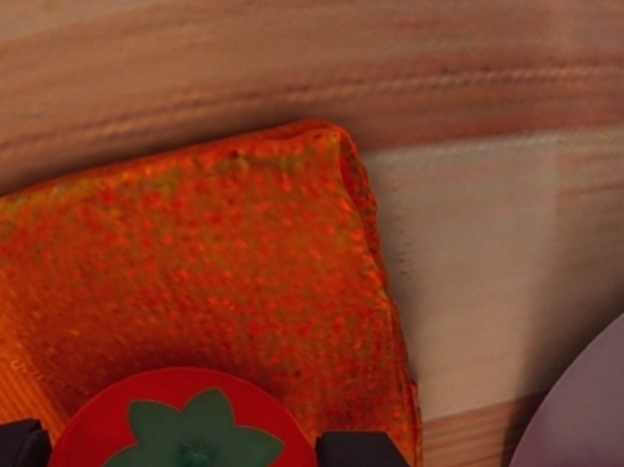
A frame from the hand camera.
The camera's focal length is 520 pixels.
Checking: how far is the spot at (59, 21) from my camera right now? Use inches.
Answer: 2.8 in
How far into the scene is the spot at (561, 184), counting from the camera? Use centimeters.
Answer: 9.2 cm
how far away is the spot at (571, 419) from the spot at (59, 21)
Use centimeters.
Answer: 11.5 cm
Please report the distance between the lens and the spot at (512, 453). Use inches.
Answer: 4.5 in
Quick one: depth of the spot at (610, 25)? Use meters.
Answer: 0.083 m
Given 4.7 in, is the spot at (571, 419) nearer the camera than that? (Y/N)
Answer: Y
